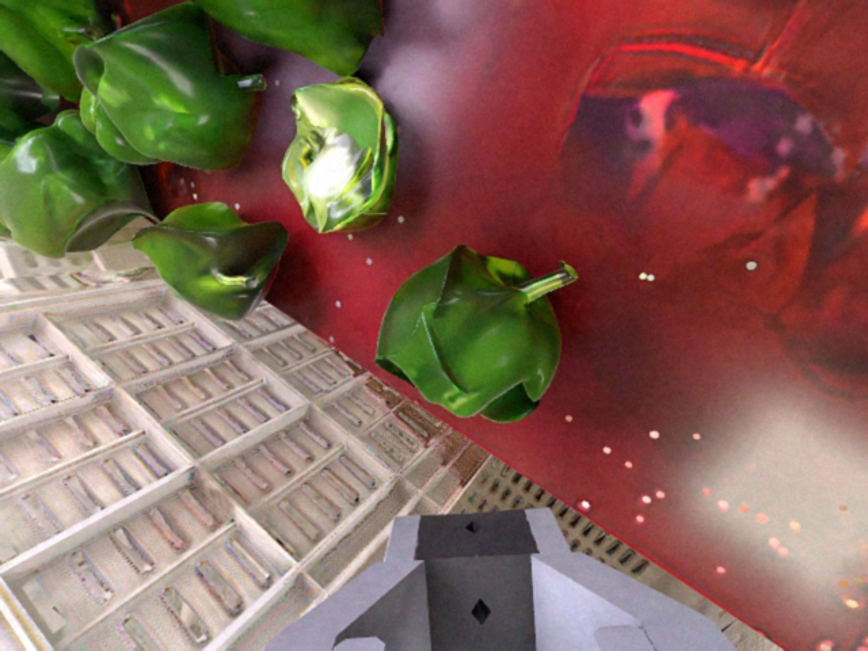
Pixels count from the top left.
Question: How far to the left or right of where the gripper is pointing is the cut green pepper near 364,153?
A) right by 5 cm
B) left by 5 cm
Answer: B)

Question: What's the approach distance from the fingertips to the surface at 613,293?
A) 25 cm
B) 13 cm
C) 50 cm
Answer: B)

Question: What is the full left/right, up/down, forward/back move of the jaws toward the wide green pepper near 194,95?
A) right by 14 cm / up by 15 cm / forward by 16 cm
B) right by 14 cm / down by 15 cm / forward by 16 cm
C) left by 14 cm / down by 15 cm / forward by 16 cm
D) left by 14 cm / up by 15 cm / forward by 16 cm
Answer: D)

